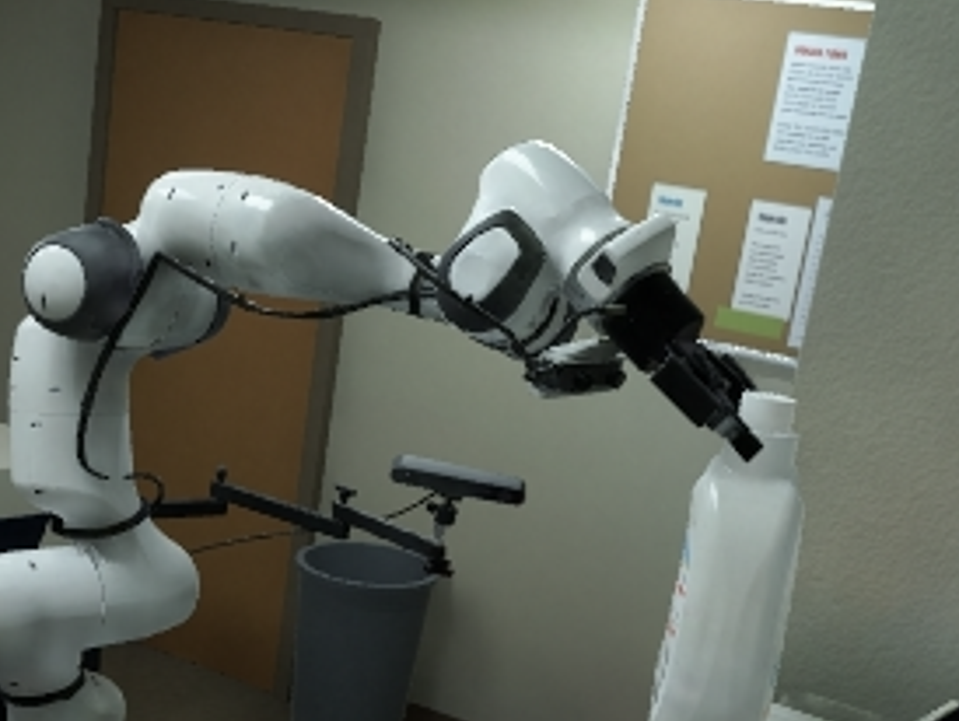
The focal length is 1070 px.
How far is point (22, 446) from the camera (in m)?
1.064
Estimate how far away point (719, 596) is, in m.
0.855
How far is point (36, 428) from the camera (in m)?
1.058
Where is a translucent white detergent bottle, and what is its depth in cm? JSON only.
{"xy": [736, 687], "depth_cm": 86.6}
